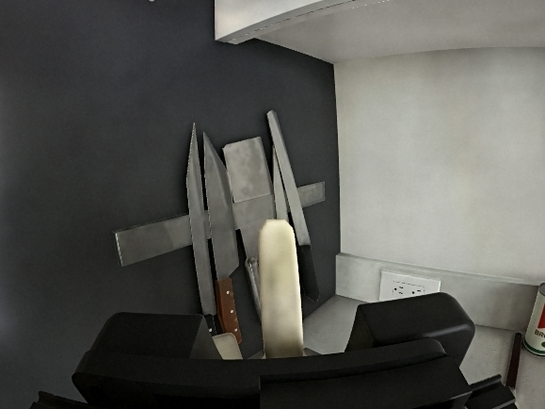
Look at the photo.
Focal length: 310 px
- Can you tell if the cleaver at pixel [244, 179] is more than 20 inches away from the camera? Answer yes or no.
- no
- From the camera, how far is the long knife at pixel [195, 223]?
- roughly 14.4 inches
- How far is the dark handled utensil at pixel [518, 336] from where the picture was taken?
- roughly 15.6 inches
